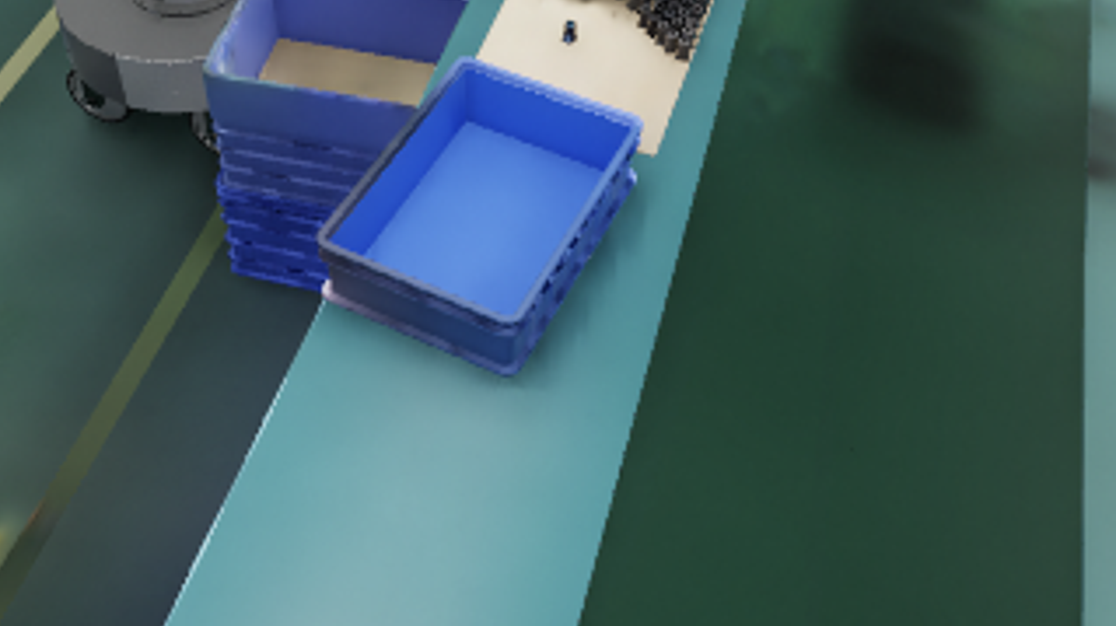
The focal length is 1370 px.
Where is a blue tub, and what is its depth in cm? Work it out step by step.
Position in the image: (509, 246)
Edge pixels: (384, 148), (582, 269)
Size in the image = sqrt((582 - 384)^2 + (269 - 148)^2) = 232 px
Physical size ≈ 30.5 cm
Distance = focal length * physical size / size in the image = 1370 * 30.5 / 232 = 180.1 cm
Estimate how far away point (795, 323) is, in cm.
177.2
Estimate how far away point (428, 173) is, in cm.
193.5
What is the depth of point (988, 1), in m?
2.217
